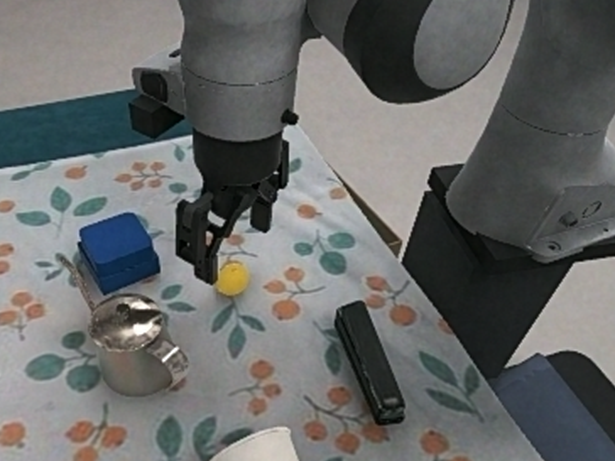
(1) The silver metal pitcher at <120, 374> or the blue square block, farther from camera?
Solution: the blue square block
(2) Distance of the blue square block at <130, 249> relative to the black stapler at <357, 325>?
Solution: ~9.7 inches
(3) How wide do my fingers need to spread to hold the pitcher lid?
Solution: ~2.5 inches
(4) The blue square block — how wide is it in reality?
Solution: ~3.1 inches
